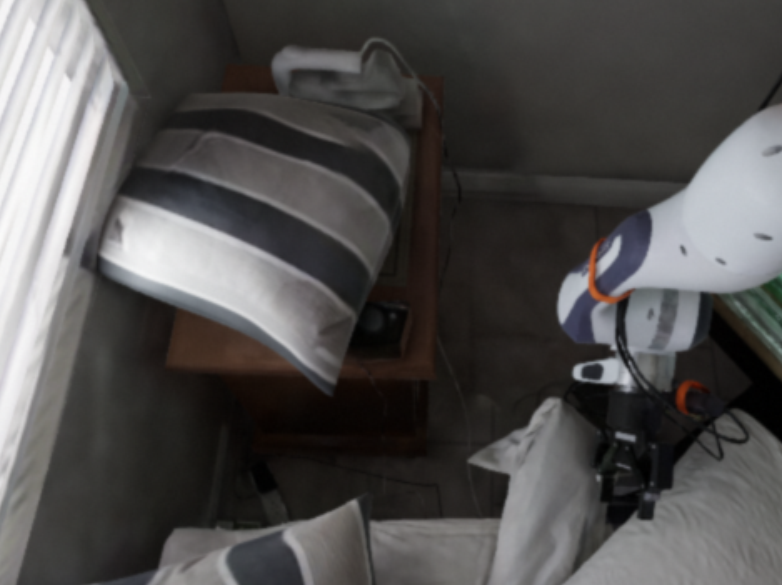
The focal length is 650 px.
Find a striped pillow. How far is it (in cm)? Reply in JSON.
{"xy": [302, 267], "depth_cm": 87.7}
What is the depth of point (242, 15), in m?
1.411
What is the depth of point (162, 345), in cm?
115.6
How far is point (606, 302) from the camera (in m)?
0.696
